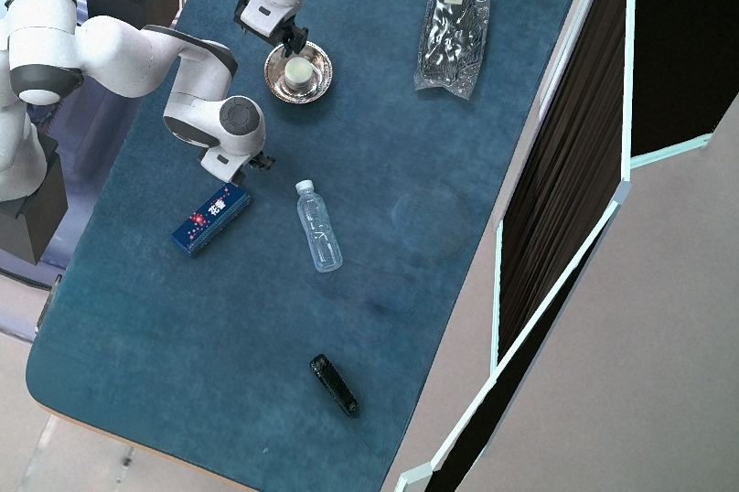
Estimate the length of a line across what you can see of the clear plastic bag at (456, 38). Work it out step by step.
Physical span ~ 12.4 cm
Opposite edges: (421, 33), (484, 42)
Span in the image = sqrt((484 - 421)**2 + (42 - 33)**2) = 64 px
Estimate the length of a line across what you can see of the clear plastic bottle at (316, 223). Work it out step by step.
Physical span ~ 16.3 cm
Opposite edges: (305, 189), (331, 270)
Span in the image = sqrt((331 - 305)**2 + (270 - 189)**2) = 85 px
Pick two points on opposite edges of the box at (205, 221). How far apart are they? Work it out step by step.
Physical span ~ 16.5 cm
Opposite edges: (179, 247), (241, 188)
Span in the image = sqrt((241 - 179)**2 + (247 - 188)**2) = 86 px
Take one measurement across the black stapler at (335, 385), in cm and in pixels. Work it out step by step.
Physical span ~ 12.6 cm
Opposite edges: (314, 357), (355, 412)
Span in the image = sqrt((355 - 314)**2 + (412 - 357)**2) = 69 px
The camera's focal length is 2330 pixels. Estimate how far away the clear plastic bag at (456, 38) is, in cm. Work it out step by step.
Distance = focal length * physical span / span in the image = 2330 * 12.4 / 64 = 451.4 cm
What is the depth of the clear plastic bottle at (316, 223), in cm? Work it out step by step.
Distance = focal length * physical span / span in the image = 2330 * 16.3 / 85 = 446.8 cm
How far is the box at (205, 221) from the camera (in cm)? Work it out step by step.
Distance = focal length * physical span / span in the image = 2330 * 16.5 / 86 = 447.0 cm
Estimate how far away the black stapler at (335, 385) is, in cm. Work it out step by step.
Distance = focal length * physical span / span in the image = 2330 * 12.6 / 69 = 425.5 cm
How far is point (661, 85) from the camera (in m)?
4.763
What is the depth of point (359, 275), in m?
4.435
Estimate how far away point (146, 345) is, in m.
4.381
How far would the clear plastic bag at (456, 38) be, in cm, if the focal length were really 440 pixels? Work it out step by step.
Distance = focal length * physical span / span in the image = 440 * 12.4 / 64 = 85.2 cm
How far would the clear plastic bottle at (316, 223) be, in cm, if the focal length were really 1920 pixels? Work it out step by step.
Distance = focal length * physical span / span in the image = 1920 * 16.3 / 85 = 368.2 cm
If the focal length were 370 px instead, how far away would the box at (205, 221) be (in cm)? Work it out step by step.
Distance = focal length * physical span / span in the image = 370 * 16.5 / 86 = 71.0 cm
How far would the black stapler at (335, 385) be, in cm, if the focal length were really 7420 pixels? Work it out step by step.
Distance = focal length * physical span / span in the image = 7420 * 12.6 / 69 = 1355.0 cm
